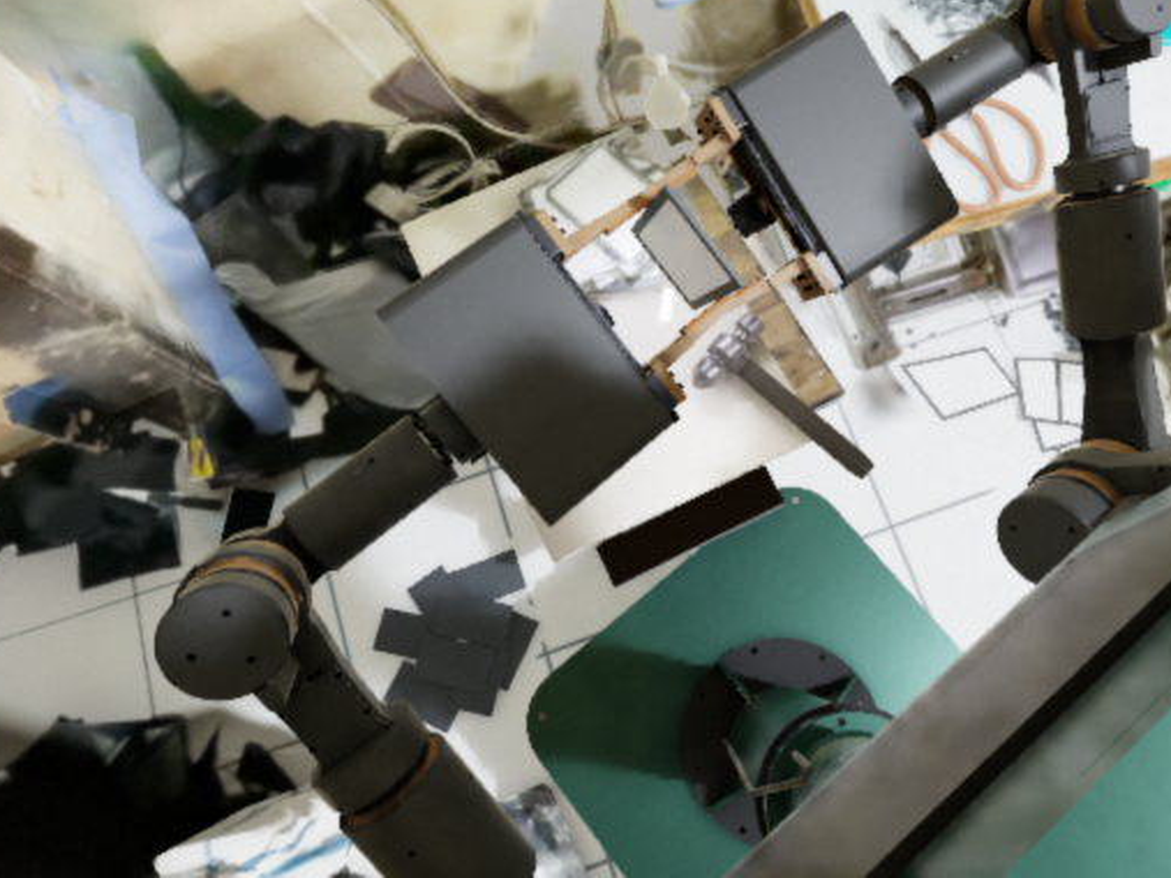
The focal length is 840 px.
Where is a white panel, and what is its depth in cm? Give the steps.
Location: (948, 375)
Edge pixels: (950, 353), (969, 410)
Apparent span = √((969 - 950)² + (410 - 353)²) = 60 px
Real span ≈ 10.3 cm
Depth = focal length × real span / apparent span = 840 × 10.3 / 60 = 144.2 cm
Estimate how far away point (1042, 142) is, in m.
0.726
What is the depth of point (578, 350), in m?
0.439
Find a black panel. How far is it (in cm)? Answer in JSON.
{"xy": [396, 631], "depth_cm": 132.2}
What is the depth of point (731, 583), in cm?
110.4
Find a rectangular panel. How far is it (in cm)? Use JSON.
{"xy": [710, 283], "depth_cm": 48.4}
